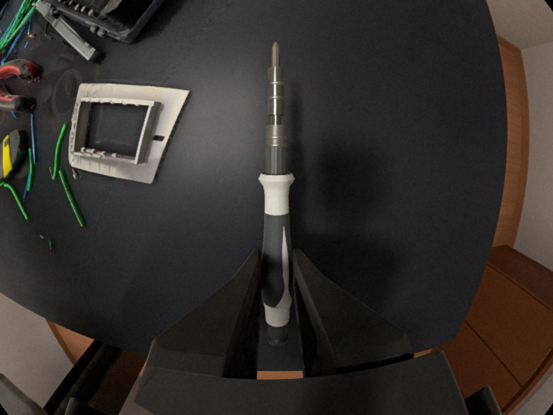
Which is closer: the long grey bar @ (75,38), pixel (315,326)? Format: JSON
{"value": "pixel (315,326)"}
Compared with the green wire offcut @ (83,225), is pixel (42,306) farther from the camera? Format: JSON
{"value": true}
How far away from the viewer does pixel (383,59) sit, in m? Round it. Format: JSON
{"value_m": 0.13}
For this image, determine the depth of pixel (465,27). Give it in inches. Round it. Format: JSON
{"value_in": 4}
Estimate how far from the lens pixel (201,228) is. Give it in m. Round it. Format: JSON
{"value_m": 0.16}
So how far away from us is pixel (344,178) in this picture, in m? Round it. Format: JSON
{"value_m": 0.15}
